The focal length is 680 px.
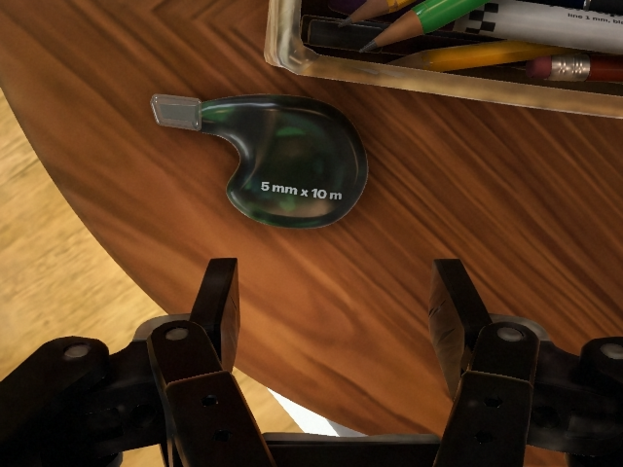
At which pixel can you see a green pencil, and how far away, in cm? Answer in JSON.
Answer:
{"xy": [423, 22], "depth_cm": 19.1}

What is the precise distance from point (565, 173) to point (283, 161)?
12.0 centimetres

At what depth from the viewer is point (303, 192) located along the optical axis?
0.837 feet

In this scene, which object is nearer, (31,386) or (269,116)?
(31,386)

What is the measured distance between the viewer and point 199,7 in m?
0.253

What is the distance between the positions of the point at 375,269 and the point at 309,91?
0.078 metres

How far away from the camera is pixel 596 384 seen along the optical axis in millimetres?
130

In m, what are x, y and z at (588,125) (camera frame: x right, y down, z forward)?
(0.114, -0.044, 0.280)

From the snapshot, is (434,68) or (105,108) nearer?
(434,68)

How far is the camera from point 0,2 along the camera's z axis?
24.6 cm

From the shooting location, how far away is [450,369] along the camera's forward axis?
0.159 metres

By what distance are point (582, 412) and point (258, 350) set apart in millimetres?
175

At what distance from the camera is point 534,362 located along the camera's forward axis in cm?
12.7

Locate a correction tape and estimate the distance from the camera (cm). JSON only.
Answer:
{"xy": [319, 151], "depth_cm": 25.2}

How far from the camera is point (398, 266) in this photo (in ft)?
0.941

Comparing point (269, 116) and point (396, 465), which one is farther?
point (269, 116)

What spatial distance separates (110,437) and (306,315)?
6.29 inches

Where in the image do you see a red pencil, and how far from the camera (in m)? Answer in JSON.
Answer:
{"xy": [594, 67], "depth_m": 0.214}

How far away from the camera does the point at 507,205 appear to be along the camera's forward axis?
28.5cm

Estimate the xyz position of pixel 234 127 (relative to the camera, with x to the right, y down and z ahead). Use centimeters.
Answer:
(-2.9, -3.9, 25.2)
